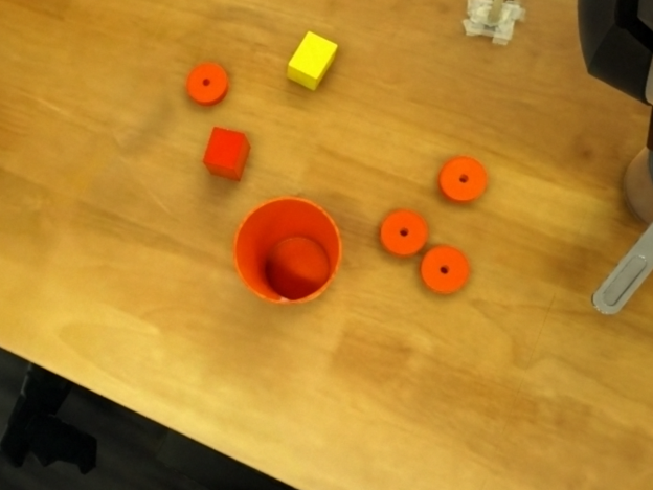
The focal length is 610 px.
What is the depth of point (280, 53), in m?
0.550
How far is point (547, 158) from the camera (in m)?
0.496
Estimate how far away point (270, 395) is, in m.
0.500
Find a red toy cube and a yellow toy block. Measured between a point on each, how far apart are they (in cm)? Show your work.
Red toy cube: at (223, 141), depth ≈ 50.9 cm
Yellow toy block: at (301, 68), depth ≈ 51.4 cm
Difference across the image ≈ 9.0 cm
Depth difference = 51.4 − 50.9 = 0.5 cm
Distance = √(difference across the image² + depth difference²) = √(9.0² + 0.5²) = 9.0 cm
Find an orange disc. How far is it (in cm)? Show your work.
Position in the image: (435, 279)
Opposite edges: (419, 269), (469, 269)
Apparent size = 469 − 419 = 50 px
Physical size ≈ 3.8 cm
Distance = focal length × physical size / apparent size = 610 × 3.8 / 50 = 46.4 cm
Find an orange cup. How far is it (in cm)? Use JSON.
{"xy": [292, 244], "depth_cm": 51.5}
